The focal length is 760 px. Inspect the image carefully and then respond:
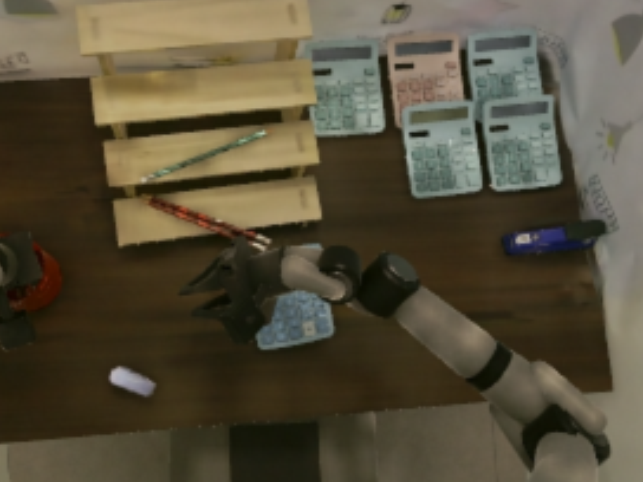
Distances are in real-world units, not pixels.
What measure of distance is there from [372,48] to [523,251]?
0.42 m

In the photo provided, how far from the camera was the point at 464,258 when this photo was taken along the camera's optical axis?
4.135 ft

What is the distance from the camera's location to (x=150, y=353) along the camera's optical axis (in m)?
1.18

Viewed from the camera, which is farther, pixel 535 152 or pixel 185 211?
pixel 535 152

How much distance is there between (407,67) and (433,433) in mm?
1028

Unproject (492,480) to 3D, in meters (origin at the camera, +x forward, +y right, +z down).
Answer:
(1.934, 0.440, 0.615)

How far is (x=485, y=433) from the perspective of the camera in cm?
195.3

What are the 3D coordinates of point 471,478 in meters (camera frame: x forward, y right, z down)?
(1.929, 0.384, 0.607)

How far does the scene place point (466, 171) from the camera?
127.7 cm

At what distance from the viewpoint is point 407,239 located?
1255mm

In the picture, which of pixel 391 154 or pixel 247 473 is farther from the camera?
pixel 247 473

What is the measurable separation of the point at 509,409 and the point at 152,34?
664mm

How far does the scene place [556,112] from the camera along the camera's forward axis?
4.351ft

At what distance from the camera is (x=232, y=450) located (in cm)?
168.0

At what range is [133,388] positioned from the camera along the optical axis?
1127 millimetres

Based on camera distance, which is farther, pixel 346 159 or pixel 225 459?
pixel 225 459

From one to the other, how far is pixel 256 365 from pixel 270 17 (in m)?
0.52
